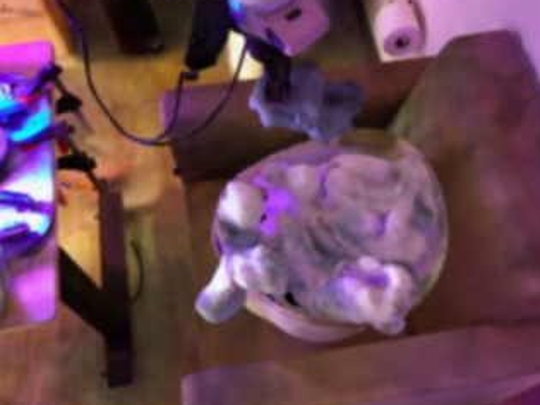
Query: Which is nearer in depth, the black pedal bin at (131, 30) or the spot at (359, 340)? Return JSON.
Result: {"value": "spot at (359, 340)"}
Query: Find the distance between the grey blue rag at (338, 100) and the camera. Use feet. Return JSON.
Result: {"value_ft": 2.7}
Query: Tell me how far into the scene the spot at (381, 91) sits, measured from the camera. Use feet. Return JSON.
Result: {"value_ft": 4.0}
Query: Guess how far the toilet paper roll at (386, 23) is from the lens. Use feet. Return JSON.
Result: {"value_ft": 5.1}
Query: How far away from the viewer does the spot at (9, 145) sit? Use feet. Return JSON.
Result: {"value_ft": 3.6}
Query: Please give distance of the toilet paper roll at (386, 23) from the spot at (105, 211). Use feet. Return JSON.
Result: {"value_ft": 3.5}
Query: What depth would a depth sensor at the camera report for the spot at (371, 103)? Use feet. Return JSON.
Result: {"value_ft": 4.0}
